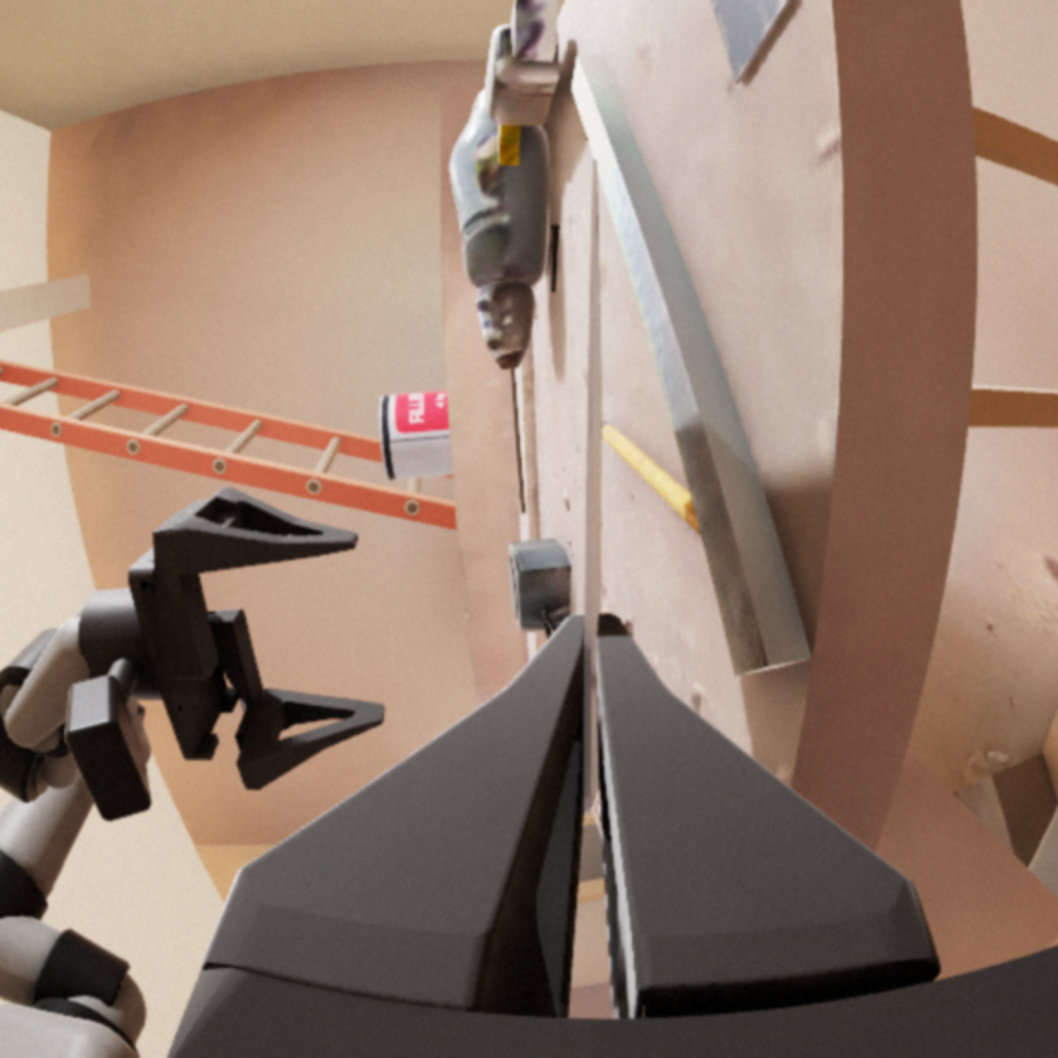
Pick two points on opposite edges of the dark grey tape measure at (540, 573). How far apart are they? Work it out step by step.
Real size ≈ 7.3 cm
Edge pixels: (540, 540), (540, 630)
Size in the image = 630 - 540 = 90 px
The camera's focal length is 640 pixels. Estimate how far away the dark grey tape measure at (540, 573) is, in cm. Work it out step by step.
Depth = focal length * real size / size in the image = 640 * 7.3 / 90 = 51.9 cm
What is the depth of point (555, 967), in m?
0.072
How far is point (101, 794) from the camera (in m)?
0.167
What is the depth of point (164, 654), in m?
0.232
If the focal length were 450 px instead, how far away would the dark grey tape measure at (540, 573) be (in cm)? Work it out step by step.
Depth = focal length * real size / size in the image = 450 * 7.3 / 90 = 36.5 cm
